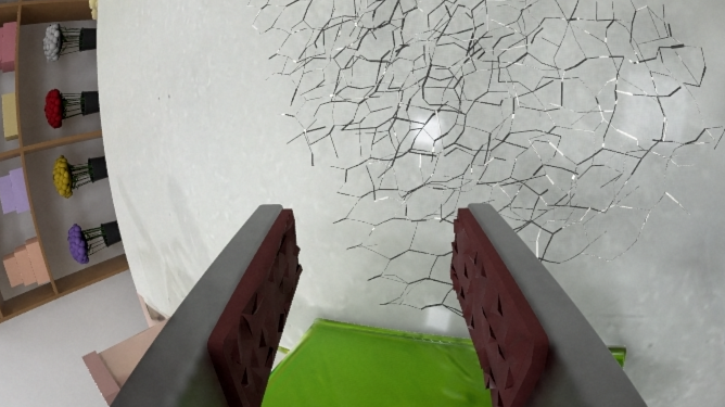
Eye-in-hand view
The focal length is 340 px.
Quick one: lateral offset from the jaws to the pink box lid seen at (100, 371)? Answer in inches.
10.8 inches left.
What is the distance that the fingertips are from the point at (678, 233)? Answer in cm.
Roughly 11.3 centimetres.
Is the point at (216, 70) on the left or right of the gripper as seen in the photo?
Left.
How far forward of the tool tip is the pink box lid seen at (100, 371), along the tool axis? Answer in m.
Roughly 0.101 metres.
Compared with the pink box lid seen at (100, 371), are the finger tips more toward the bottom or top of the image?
Top.
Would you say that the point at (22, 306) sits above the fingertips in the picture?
No.
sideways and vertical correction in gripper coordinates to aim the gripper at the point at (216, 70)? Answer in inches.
4.0 inches left, 1.7 inches up.
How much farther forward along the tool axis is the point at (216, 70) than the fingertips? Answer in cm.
Roughly 15.5 centimetres.
